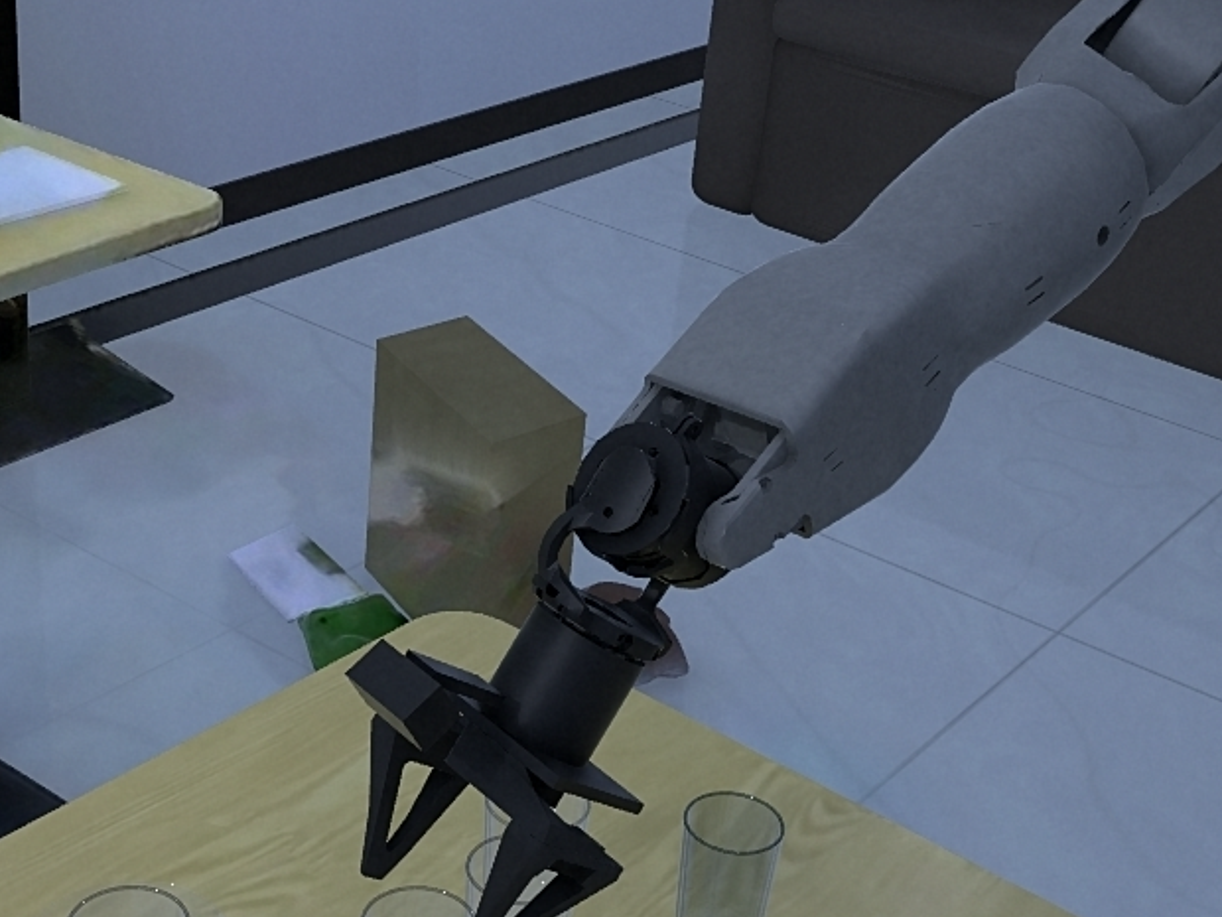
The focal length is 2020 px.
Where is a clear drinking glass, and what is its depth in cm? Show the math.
Position in the image: (744, 829)
Edges: (678, 873), (770, 892)
Size in the image = √((770 − 678)² + (892 − 873)²) = 94 px
Actual size ≈ 4.7 cm
Depth = focal length × actual size ÷ size in the image = 2020 × 4.7 ÷ 94 = 101.0 cm
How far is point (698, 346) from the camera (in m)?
0.931
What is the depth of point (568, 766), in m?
0.895
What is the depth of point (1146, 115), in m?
1.021
